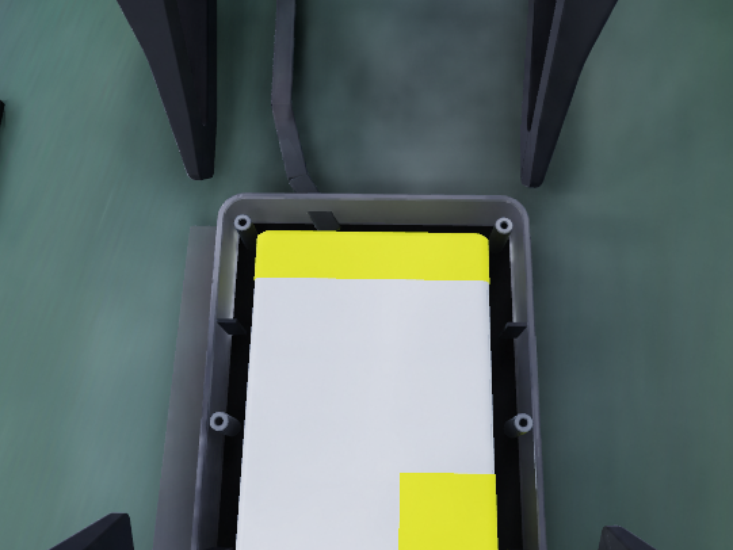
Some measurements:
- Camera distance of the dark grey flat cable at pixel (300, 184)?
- About 184 millimetres.
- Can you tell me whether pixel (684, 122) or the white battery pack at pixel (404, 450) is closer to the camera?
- The white battery pack at pixel (404, 450).
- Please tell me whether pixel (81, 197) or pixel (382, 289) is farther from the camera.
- Pixel (81, 197).
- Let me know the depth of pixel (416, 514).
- About 142 millimetres.
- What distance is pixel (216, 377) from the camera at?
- About 163 millimetres.
